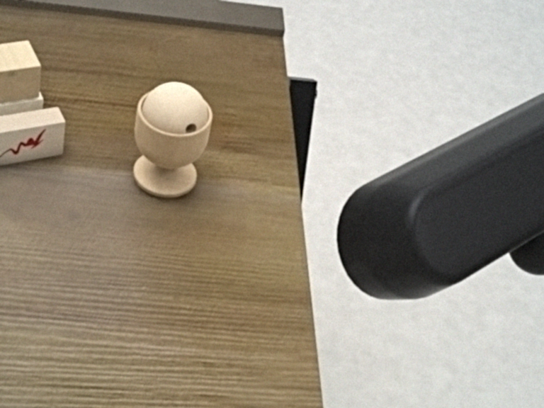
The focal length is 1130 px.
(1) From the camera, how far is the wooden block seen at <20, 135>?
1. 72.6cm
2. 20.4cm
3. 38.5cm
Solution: 1
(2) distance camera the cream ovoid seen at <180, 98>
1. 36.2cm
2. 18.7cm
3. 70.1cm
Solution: 3
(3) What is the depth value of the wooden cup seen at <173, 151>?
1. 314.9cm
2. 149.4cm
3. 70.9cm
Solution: 3
